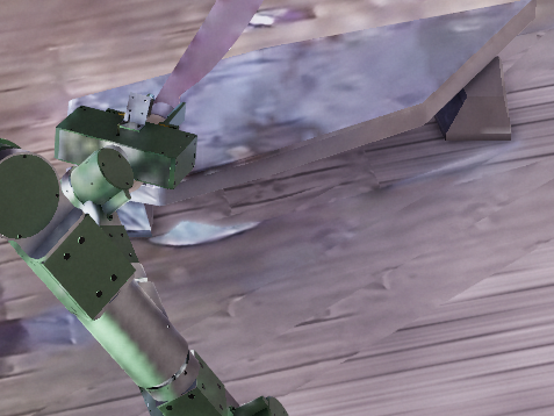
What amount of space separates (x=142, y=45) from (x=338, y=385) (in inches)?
25.57

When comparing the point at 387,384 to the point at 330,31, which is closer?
the point at 387,384

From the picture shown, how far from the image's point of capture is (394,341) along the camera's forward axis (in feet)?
7.254

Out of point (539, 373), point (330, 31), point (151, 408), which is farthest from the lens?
point (330, 31)

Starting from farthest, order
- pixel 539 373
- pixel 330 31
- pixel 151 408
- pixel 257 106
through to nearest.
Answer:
1. pixel 330 31
2. pixel 257 106
3. pixel 539 373
4. pixel 151 408

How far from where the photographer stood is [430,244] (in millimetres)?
2304

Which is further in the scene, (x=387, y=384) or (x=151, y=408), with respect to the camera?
(x=387, y=384)

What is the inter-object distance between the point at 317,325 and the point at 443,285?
0.558 ft

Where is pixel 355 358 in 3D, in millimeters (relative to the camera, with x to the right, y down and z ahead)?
(97, 185, 2197)

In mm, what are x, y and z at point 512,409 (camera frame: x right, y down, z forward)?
(283, 242, 2139)

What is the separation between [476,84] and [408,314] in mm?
358

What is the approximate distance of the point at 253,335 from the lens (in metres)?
2.227

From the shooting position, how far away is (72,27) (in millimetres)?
2591

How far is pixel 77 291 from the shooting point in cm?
168.1

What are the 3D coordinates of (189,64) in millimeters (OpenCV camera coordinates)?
(-112, -184, 2287)

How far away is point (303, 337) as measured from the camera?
222.1 cm

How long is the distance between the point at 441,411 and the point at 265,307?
268 mm

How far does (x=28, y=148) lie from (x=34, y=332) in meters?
0.313

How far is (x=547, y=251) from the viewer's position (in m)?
2.288

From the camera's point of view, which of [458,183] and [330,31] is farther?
[330,31]

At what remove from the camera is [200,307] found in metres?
2.259

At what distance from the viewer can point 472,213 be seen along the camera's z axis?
2334 millimetres

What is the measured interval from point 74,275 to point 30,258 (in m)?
0.044
